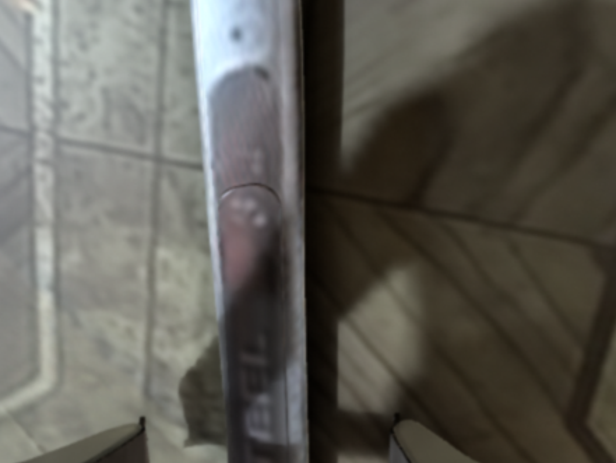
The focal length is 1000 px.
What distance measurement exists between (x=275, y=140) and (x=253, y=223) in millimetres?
13

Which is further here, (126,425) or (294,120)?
(126,425)

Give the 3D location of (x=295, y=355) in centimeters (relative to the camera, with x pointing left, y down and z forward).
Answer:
(0.2, 1.9, 15.2)

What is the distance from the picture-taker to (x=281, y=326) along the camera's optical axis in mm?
149

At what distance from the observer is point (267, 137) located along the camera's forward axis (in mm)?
135

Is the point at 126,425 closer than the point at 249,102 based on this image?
No

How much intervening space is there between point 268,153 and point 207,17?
20mm

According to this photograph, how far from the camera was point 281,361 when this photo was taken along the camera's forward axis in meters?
0.152

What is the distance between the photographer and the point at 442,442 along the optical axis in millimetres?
140

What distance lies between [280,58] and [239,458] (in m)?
0.069

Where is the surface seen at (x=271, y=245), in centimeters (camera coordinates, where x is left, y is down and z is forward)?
(0.5, 0.2, 14.3)

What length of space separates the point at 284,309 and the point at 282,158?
0.97 inches

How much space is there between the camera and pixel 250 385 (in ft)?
0.511

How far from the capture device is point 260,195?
13.9 cm

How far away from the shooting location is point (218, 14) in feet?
0.421

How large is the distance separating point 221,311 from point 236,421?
0.067ft

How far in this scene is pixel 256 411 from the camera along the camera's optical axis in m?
0.158

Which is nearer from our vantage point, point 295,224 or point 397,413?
point 295,224

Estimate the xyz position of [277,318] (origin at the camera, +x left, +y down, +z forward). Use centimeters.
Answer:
(0.5, 1.3, 14.9)

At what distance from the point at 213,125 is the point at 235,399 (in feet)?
0.152

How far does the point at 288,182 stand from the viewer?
0.453ft
